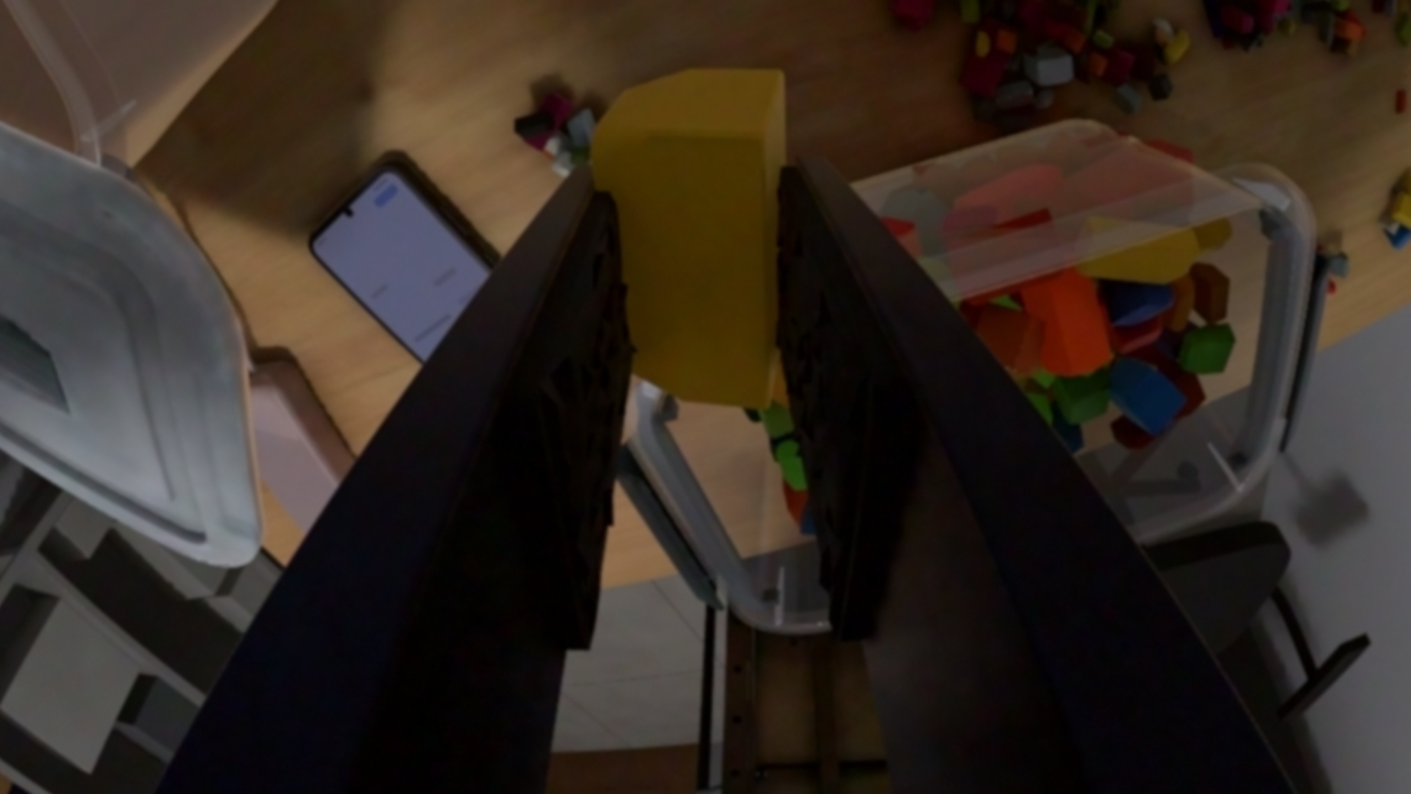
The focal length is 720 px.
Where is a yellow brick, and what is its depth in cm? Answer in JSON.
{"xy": [713, 169], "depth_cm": 7.3}
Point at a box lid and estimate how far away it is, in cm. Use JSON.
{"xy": [171, 425], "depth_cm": 20.1}
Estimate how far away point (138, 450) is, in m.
0.207
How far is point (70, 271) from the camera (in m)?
0.159
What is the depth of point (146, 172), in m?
0.327
